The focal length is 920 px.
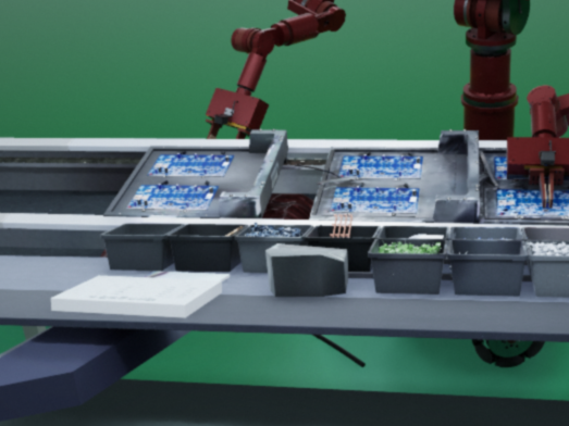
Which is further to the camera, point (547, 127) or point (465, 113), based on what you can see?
point (465, 113)

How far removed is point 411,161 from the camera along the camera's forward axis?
73.65 inches

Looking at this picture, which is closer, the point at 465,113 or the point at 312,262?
the point at 312,262

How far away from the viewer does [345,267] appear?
4.686 ft

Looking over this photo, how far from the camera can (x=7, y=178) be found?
2.163 m

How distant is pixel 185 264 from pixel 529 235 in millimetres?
592

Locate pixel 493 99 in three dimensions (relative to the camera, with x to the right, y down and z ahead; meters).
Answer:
(0.521, -0.283, 2.282)

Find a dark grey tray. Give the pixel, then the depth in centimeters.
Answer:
(445,186), 177.2 centimeters

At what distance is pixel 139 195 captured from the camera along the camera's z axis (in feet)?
6.042

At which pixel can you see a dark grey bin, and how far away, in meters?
(507, 266), 1.359 meters

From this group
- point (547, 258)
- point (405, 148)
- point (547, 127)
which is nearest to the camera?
point (547, 258)

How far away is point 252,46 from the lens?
2234 millimetres

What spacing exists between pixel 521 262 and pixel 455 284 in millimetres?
103

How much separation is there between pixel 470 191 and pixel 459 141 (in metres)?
0.244

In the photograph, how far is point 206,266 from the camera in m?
1.587

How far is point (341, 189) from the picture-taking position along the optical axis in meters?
1.792

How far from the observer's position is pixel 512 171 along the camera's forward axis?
1710 millimetres

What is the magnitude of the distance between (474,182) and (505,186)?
103 mm

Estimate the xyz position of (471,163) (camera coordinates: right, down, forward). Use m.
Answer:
(0.356, -0.094, 1.744)
